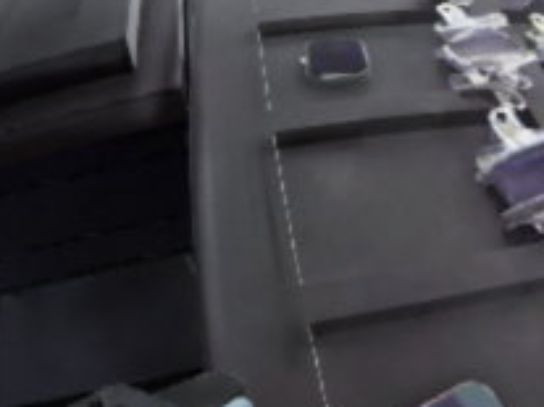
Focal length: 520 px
farther of the point at (524, 300) and the point at (177, 195) - the point at (177, 195)
the point at (385, 82) depth from viewpoint - 31 cm
depth diff the point at (498, 53) - the point at (516, 403) - 10 cm
measured depth of the point at (24, 282) - 53 cm
the point at (240, 27) camera range - 34 cm
the point at (385, 82) to the point at (524, 300) dist - 16 cm
